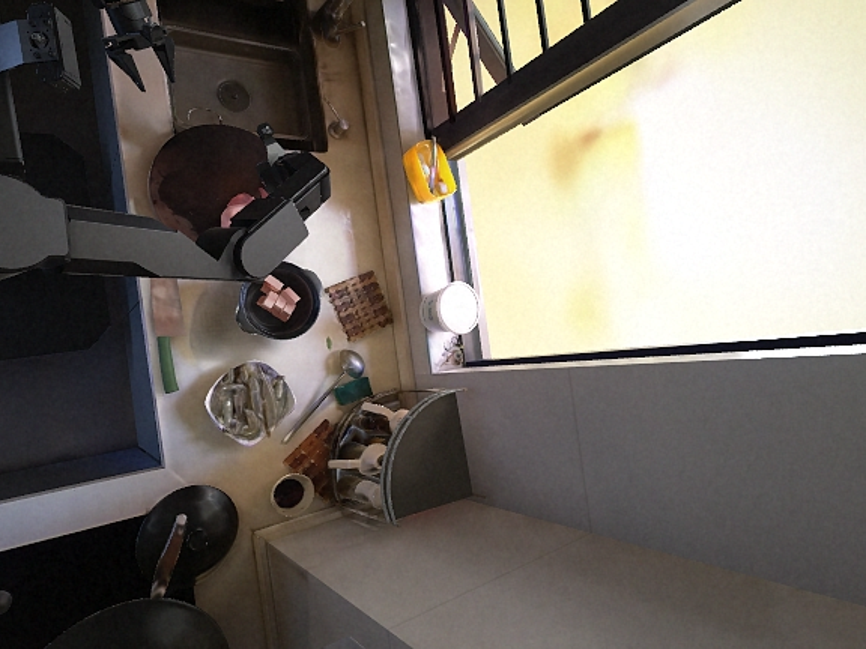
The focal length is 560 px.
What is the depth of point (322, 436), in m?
1.407
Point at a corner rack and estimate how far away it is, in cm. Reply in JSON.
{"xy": [432, 470], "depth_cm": 125.2}
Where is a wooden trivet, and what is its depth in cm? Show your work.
Pixel: (364, 308)
Edges: (349, 279), (371, 333)
Span in pixels = √((371 − 349)² + (333 − 279)²) = 58 px
Physical span ≈ 15.4 cm
Distance from the camera = focal length × physical span / span in pixels = 560 × 15.4 / 58 = 148.7 cm
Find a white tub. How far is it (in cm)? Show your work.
Pixel: (463, 313)
Edges: (419, 307), (479, 307)
Span in pixels = 479 − 419 = 60 px
Physical span ≈ 15.1 cm
Distance from the camera = focal length × physical span / span in pixels = 560 × 15.1 / 60 = 140.9 cm
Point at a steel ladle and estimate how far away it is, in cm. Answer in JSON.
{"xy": [351, 368], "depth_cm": 142.5}
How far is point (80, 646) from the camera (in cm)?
93.0
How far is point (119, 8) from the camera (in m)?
1.027
